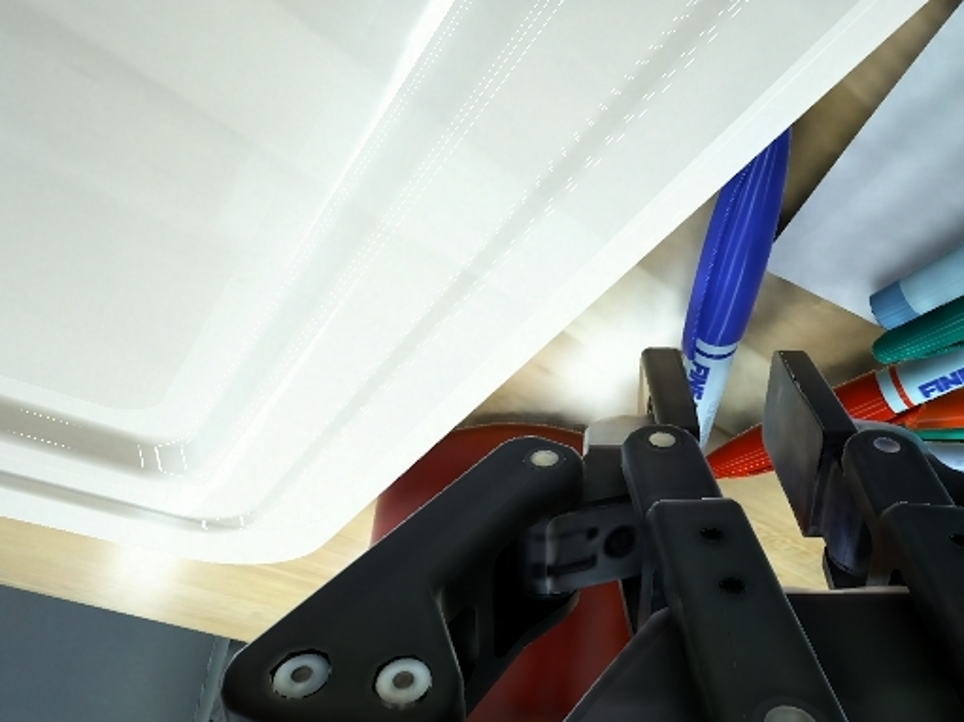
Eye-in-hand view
Q1. Determine whether the spot at [291, 596] is positioned to the right of the gripper in the frame.
A1. no

Q2. What is the distance between the camera and the spot at [291, 596]?
A2. 31.0 cm

Q3. 11 cm forward along the gripper axis — would that still leave it short of the spot at [12, 557]?
A3. no

Q4. I need to point straight at the spot at [12, 557]. How much left/right, how much up/down?
A4. 22.7 cm to the left, 10.1 cm down

Q5. what sideways move puts the gripper in line with the spot at [166, 615]?
A5. 19.8 cm to the left

